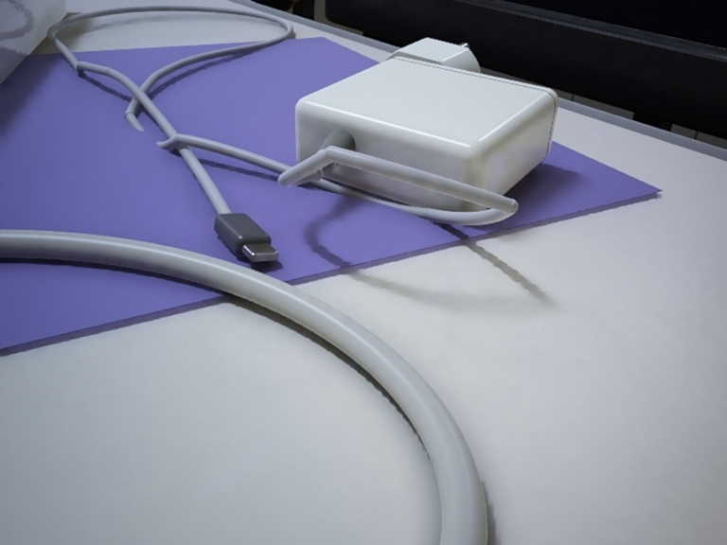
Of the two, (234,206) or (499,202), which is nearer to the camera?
(499,202)

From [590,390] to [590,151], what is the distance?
162mm

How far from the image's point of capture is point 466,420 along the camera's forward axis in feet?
0.475

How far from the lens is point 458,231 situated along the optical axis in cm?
21.7

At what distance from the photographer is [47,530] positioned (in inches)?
4.54

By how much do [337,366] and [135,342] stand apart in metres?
0.046

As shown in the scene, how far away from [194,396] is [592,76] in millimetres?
348

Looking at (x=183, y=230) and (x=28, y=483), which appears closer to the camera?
(x=28, y=483)

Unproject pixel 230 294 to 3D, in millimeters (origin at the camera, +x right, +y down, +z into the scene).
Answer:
(-33, 6, 181)

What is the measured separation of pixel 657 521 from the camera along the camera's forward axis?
0.410 ft

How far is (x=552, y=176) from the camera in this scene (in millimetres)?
261

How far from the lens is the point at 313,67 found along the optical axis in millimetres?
377

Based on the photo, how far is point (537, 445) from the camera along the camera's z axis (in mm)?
140

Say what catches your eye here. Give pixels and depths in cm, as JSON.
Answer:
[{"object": "white charger cable", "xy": [228, 224], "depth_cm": 19.6}, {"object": "tangled white cables", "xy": [110, 251], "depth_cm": 18.2}]

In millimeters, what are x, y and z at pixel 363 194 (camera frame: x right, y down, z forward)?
(0, -25, 235)

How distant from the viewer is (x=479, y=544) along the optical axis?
0.359 feet

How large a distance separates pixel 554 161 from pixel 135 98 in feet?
0.560

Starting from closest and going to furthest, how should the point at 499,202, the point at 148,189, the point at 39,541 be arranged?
the point at 39,541 < the point at 499,202 < the point at 148,189
